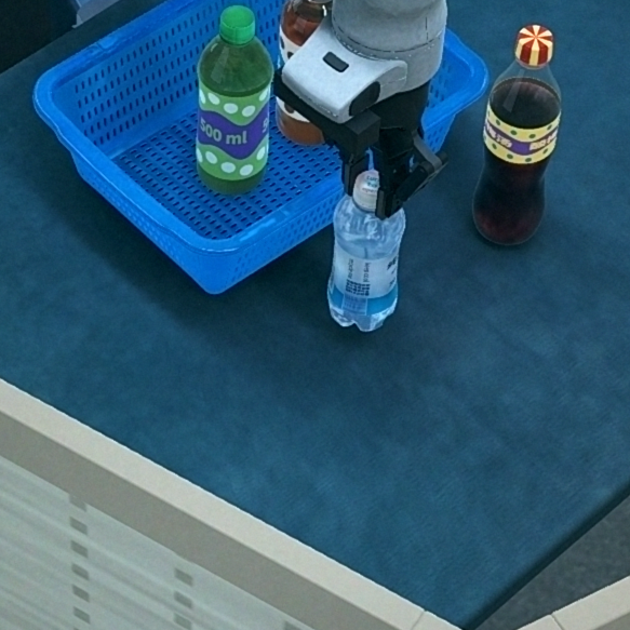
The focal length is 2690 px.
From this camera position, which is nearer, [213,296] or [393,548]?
[393,548]

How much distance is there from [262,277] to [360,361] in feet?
0.414

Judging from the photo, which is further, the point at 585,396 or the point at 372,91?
the point at 585,396

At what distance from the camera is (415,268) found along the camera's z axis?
7.916 ft

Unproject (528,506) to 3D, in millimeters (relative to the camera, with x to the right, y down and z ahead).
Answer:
(179, 160, 2254)

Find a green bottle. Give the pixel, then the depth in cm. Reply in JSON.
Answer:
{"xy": [229, 96], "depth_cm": 233.9}

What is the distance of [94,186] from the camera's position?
2.439 meters

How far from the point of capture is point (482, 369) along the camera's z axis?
234.4 centimetres

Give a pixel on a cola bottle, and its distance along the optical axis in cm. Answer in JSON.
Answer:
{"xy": [514, 160], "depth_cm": 233.6}

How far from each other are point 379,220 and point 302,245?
0.675ft

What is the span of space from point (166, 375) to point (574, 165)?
0.453 metres

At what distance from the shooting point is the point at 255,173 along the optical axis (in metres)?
2.429

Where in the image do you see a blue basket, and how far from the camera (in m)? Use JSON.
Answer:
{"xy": [121, 191], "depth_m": 2.320}

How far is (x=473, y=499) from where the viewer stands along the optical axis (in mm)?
2256

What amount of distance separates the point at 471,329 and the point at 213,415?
24.8 centimetres

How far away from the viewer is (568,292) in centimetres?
240.5

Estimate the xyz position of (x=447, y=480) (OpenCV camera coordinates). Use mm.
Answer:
(112, 139, 2267)

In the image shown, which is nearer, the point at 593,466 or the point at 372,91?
the point at 372,91

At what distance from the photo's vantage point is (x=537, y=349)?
2361 millimetres

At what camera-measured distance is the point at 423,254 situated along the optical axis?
2424 mm

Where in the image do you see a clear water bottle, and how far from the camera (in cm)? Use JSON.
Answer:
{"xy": [366, 276], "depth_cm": 226.8}
